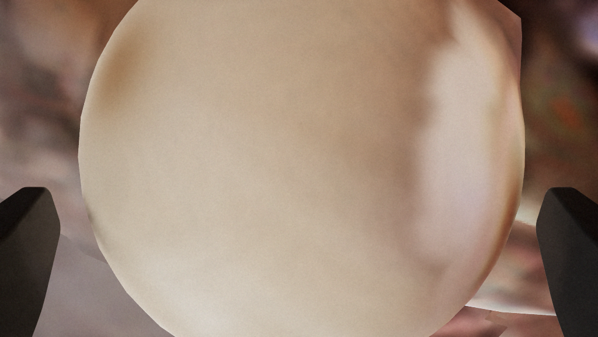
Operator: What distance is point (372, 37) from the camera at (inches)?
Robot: 3.3
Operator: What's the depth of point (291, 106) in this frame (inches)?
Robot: 3.1
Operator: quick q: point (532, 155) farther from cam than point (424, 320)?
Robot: yes
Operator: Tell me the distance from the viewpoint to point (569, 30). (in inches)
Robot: 5.1
